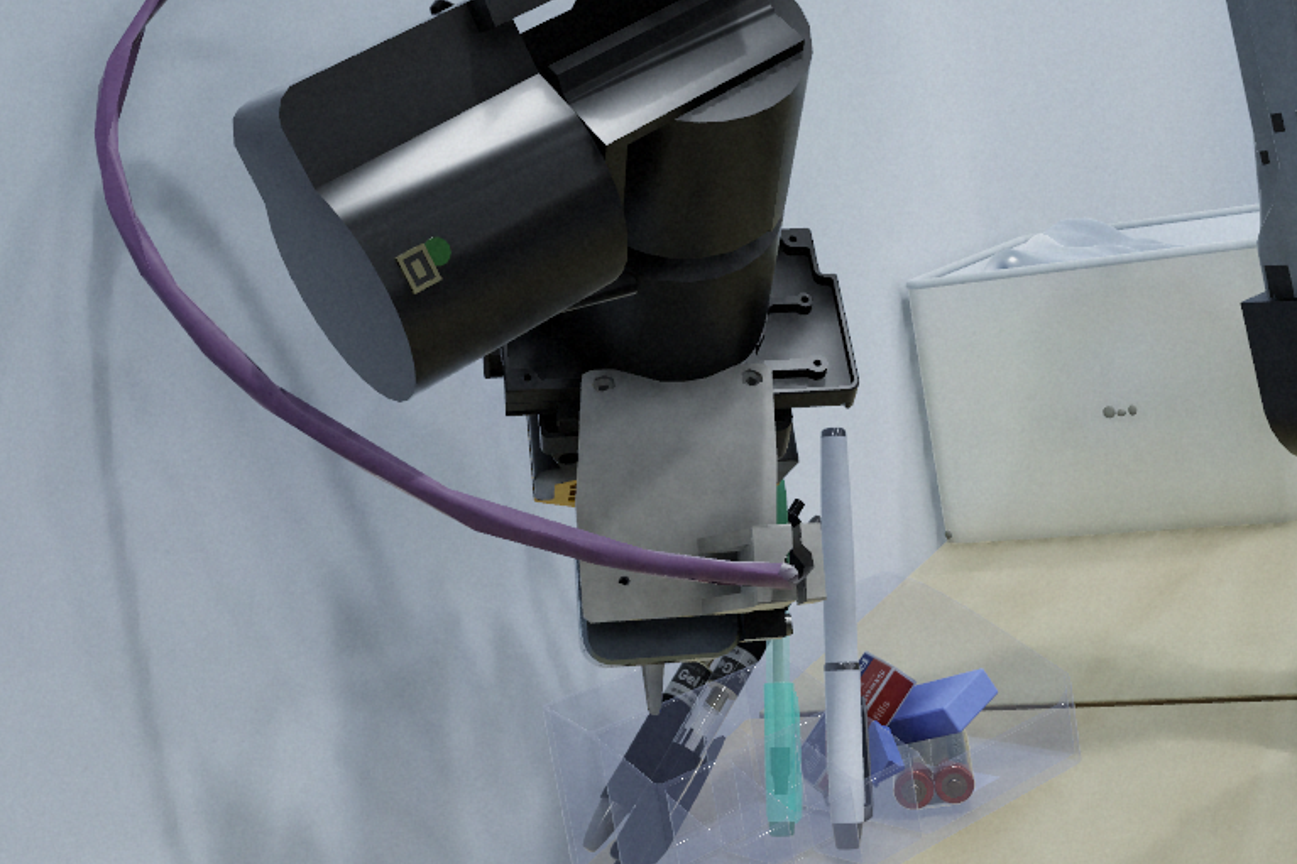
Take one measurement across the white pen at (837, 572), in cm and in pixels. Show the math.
True size ≈ 7.9 cm
Edge pixels: (832, 427), (841, 662)
Size in pixels = √((841 - 832)² + (662 - 427)²) = 235 px
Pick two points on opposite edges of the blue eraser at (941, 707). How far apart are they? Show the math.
True size ≈ 4.0 cm
Edge pixels: (891, 721), (997, 693)
Size in pixels = √((997 - 891)² + (721 - 693)²) = 110 px
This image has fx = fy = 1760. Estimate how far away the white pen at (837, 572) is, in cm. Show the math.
Depth = focal length × true size / size in pixels = 1760 × 7.9 / 235 = 59.2 cm
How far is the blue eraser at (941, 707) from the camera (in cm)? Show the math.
Depth = focal length × true size / size in pixels = 1760 × 4.0 / 110 = 64.0 cm
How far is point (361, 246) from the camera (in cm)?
35.8
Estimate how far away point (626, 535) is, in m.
0.454
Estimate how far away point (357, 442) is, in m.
0.380
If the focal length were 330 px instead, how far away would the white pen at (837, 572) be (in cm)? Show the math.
Depth = focal length × true size / size in pixels = 330 × 7.9 / 235 = 11.1 cm
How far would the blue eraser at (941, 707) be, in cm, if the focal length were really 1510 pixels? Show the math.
Depth = focal length × true size / size in pixels = 1510 × 4.0 / 110 = 54.9 cm
